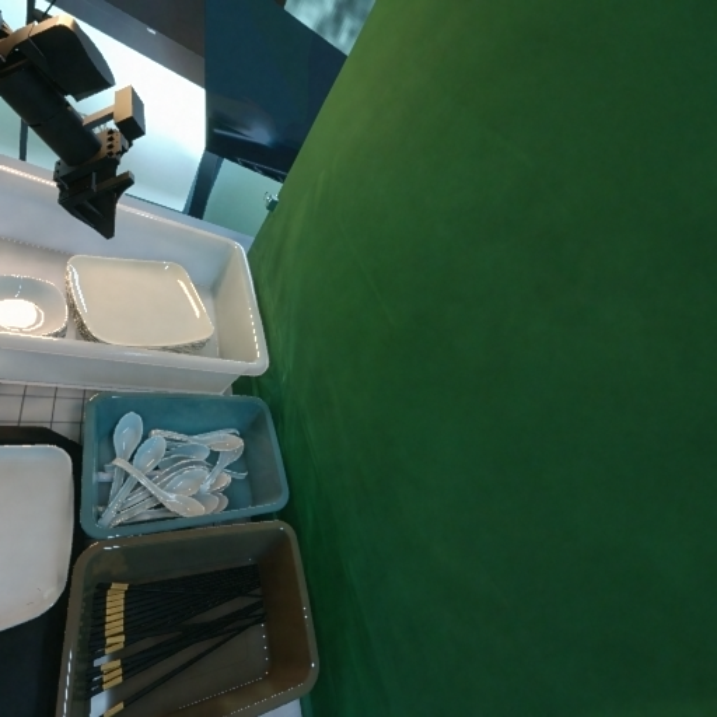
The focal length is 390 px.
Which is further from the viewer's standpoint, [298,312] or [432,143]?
[298,312]

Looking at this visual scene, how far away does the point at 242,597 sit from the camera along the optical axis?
62.9 centimetres

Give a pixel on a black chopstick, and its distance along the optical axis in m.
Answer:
(122, 705), 0.479 m

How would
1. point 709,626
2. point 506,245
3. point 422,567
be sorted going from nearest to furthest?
point 709,626 → point 506,245 → point 422,567

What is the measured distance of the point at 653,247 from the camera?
1.071 ft

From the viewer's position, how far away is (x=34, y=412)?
62.9cm

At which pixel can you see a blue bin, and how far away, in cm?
(188, 420), 72.4 cm

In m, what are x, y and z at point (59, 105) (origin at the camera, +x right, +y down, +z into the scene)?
(-0.361, -0.305, 0.475)

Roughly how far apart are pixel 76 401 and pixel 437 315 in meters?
0.624

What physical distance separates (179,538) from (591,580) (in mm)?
503

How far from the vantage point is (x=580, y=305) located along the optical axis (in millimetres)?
366

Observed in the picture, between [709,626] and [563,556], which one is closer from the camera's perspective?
[709,626]

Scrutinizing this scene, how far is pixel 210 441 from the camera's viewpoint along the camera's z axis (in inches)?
29.33

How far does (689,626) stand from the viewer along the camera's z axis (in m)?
0.279

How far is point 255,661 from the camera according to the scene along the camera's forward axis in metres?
0.587

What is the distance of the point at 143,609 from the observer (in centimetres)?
54.6

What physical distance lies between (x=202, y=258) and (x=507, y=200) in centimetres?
74.8

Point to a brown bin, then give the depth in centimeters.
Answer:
(280, 675), 56.6 centimeters

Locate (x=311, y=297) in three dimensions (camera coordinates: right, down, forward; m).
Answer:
(-0.091, -0.118, 0.763)

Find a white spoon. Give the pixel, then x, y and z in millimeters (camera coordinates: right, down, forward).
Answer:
[230, 455], at (-248, 188, 761)

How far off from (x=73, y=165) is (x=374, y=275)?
0.433 m
